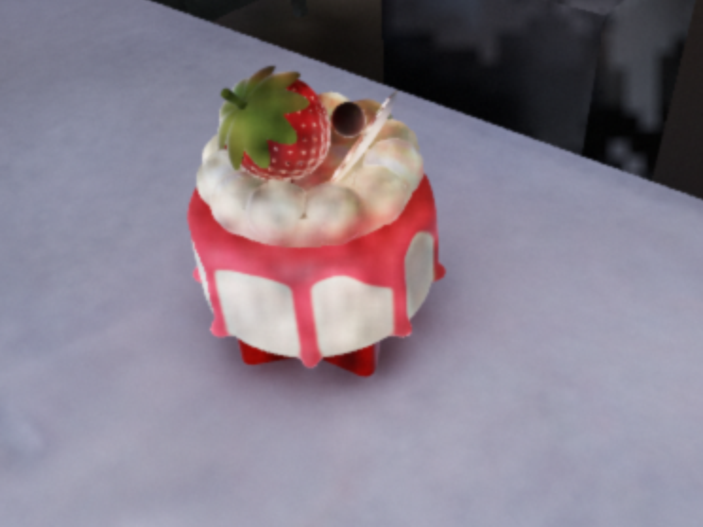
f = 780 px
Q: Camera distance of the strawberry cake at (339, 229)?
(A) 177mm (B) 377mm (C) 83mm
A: (A) 177mm
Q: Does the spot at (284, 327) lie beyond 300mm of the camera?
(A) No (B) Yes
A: (A) No
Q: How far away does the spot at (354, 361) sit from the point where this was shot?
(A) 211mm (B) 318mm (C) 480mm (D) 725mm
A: (A) 211mm
